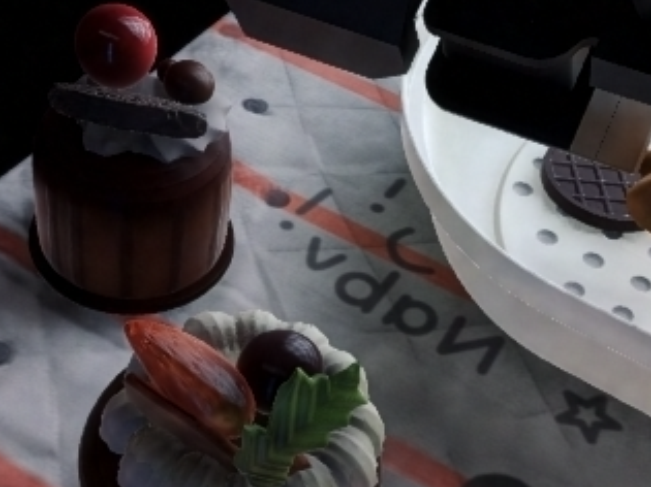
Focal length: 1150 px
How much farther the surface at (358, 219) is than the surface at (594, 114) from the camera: 16 cm.
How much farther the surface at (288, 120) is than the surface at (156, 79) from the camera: 8 cm.
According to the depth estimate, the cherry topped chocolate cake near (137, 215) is 30 cm from the camera.
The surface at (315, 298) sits 34 cm from the camera.
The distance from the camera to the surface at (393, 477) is 30 cm.
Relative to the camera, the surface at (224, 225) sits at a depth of 33 cm.
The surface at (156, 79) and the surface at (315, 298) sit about 8 cm from each other.
